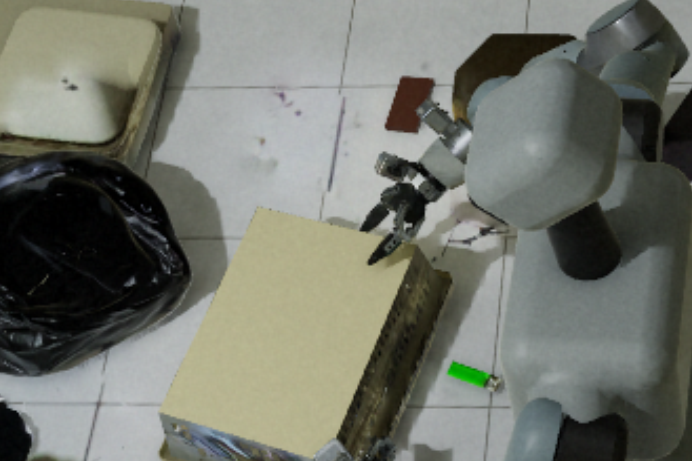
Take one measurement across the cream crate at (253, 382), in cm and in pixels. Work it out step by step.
Real size: about 32.3 cm
Edges: (204, 318), (405, 402)
Size in the image = sqrt((405 - 204)^2 + (402 - 318)^2) = 218 px
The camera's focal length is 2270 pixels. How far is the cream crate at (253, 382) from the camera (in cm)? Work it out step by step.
Distance = focal length * real size / size in the image = 2270 * 32.3 / 218 = 336.3 cm
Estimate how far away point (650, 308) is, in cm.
250.0
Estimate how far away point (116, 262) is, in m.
3.502
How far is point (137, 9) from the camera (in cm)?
383.4
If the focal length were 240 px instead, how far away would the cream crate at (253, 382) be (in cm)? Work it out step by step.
Distance = focal length * real size / size in the image = 240 * 32.3 / 218 = 35.6 cm
